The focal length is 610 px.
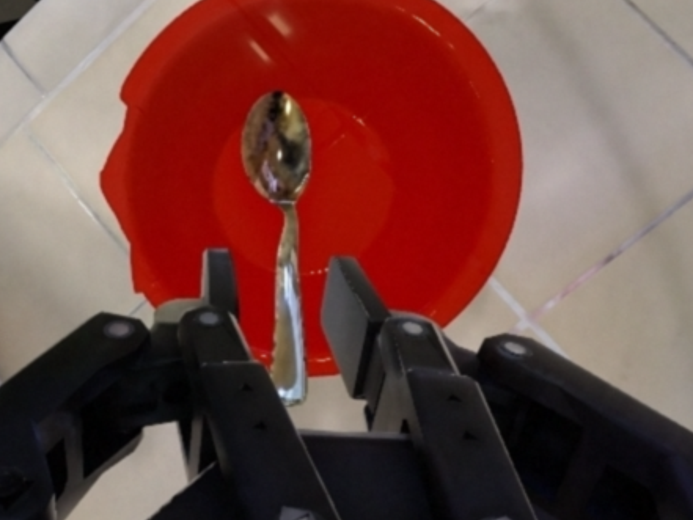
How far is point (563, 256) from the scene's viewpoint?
0.280m

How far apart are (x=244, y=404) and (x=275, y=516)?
2.1 centimetres

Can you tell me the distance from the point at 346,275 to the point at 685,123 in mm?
187

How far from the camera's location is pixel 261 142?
263mm

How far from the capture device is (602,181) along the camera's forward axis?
28.2cm

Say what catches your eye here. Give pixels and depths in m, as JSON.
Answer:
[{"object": "metal spoon", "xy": [286, 140], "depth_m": 0.265}]

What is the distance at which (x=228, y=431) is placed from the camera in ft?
0.285

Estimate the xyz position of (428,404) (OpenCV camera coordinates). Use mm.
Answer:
(11, 23, 103)

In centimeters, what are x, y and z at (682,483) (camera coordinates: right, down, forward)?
(4.6, 3.3, 10.6)

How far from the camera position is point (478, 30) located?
0.915 feet

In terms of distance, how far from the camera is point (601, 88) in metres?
0.282

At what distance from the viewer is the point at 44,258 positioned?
0.866 ft

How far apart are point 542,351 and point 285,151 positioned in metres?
0.158

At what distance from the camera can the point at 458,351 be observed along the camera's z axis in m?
0.141
